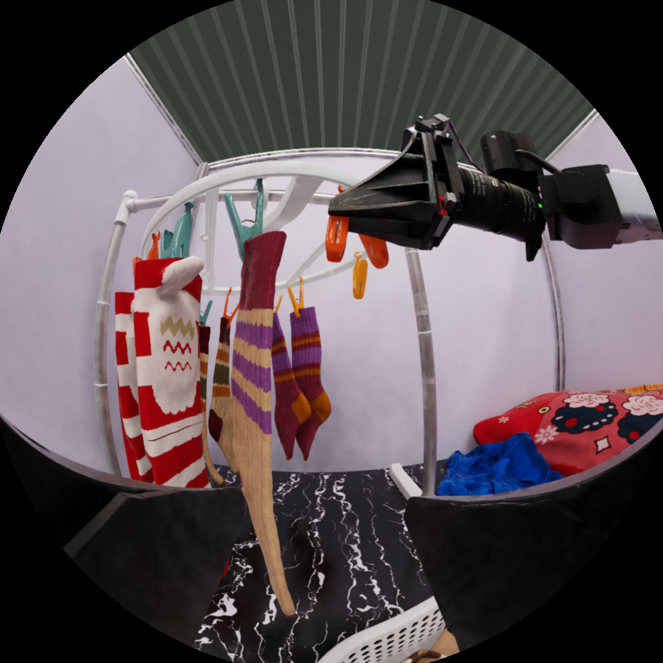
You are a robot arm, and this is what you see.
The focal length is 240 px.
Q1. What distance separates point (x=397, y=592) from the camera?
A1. Point (x=397, y=592) sits about 15.6 centimeters away.

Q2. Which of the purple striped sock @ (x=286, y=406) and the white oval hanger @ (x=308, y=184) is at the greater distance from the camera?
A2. The farther one is the purple striped sock.

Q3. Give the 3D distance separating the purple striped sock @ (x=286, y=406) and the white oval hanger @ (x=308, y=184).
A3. About 36.8 centimeters.

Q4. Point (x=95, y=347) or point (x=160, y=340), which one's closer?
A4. Point (x=160, y=340).

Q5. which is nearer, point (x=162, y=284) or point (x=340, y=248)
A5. Point (x=162, y=284) is closest.

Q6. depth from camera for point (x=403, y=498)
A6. 38.5 centimeters or so.

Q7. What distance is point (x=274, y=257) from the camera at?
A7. I'd estimate 11.2 centimeters.

